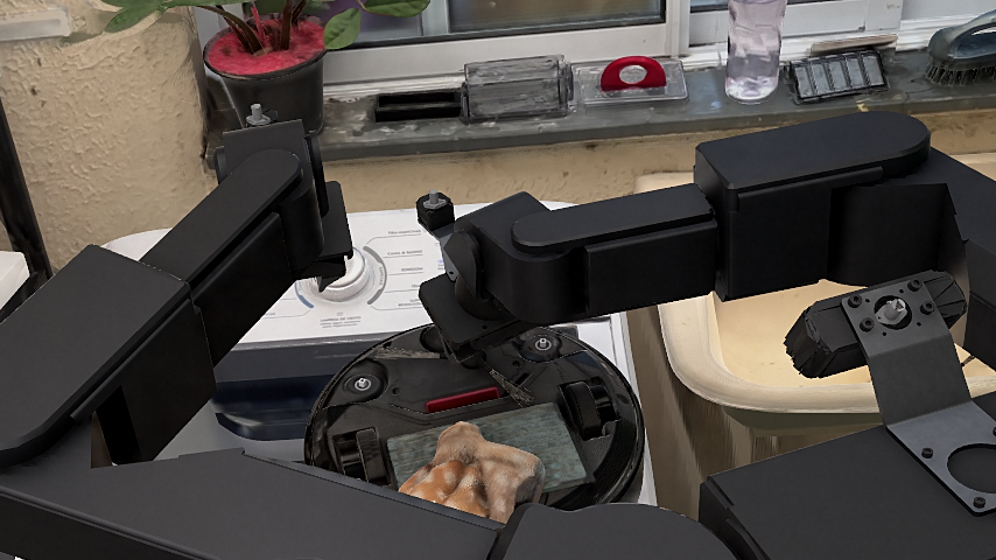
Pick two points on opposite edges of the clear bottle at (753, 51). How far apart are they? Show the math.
Real size: about 5.5 cm
Opposite edges: (727, 50), (779, 52)
Size in the image = sqrt((779 - 727)^2 + (52 - 50)^2) = 52 px
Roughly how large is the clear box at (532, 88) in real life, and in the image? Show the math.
Real size: about 12.3 cm
Opposite edges: (461, 95), (573, 85)
Size in the image = sqrt((573 - 461)^2 + (95 - 85)^2) = 112 px
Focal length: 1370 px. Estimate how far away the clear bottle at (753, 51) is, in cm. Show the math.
Distance = focal length * real size / size in the image = 1370 * 5.5 / 52 = 144.9 cm
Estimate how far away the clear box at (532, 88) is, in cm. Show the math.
Distance = focal length * real size / size in the image = 1370 * 12.3 / 112 = 150.5 cm
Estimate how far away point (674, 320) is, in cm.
135.2
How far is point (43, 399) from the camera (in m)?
0.76
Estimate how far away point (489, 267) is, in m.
1.07
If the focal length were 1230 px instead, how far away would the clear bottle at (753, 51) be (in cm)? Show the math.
Distance = focal length * real size / size in the image = 1230 * 5.5 / 52 = 130.1 cm
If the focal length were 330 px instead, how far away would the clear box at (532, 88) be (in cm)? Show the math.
Distance = focal length * real size / size in the image = 330 * 12.3 / 112 = 36.2 cm
